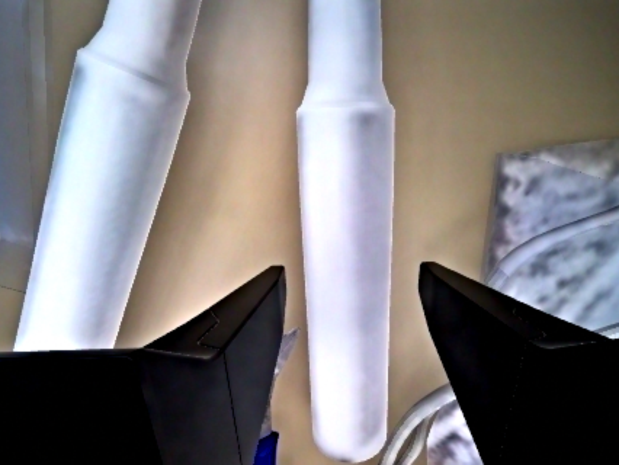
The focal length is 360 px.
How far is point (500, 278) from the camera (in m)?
0.123
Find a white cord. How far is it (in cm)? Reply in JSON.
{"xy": [571, 228], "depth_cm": 12.3}
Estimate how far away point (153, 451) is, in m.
0.042
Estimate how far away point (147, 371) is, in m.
0.040
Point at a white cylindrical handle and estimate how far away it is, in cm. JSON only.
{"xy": [350, 111], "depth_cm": 10.1}
